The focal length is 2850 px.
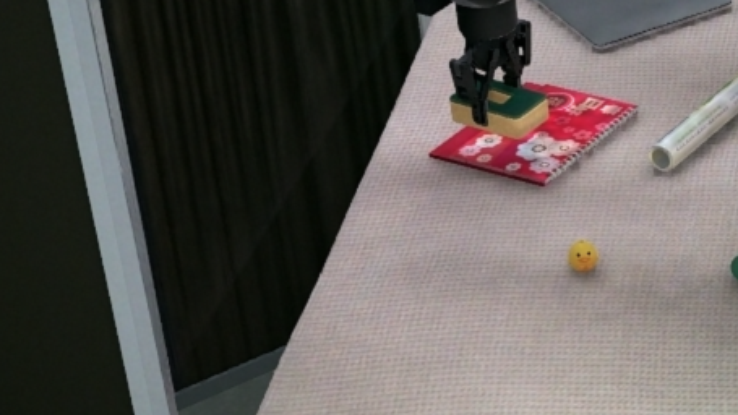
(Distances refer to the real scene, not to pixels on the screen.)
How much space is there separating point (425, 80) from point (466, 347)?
0.668 meters

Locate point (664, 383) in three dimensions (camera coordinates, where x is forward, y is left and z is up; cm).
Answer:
(315.7, -32.7, -19.5)

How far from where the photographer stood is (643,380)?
3.168 meters

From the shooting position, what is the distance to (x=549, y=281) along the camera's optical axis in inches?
132.70

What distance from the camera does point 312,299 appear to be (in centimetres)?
340.6

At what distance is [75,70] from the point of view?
250.7 cm

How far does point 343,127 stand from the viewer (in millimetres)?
4380

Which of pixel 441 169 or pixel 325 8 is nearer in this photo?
pixel 441 169

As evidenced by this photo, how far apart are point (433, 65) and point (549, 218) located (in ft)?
1.504

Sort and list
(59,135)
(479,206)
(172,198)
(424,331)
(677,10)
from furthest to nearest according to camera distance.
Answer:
(172,198), (677,10), (479,206), (424,331), (59,135)

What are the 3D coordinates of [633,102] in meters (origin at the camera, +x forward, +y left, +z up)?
(3.719, -0.345, 0.137)

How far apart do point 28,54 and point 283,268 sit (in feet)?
6.205

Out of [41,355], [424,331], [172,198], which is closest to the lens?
[41,355]

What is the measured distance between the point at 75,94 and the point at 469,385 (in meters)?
0.831

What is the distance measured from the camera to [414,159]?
366.5cm

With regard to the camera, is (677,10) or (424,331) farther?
(677,10)

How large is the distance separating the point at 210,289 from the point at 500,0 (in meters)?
1.166

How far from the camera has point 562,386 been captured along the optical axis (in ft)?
10.425

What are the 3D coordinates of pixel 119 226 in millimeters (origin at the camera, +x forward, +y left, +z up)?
(2583, 227, -17)

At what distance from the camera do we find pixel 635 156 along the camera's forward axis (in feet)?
11.804

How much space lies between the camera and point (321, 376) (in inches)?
128.27

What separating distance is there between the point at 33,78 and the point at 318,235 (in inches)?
74.39

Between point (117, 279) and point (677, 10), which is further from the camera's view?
point (677, 10)
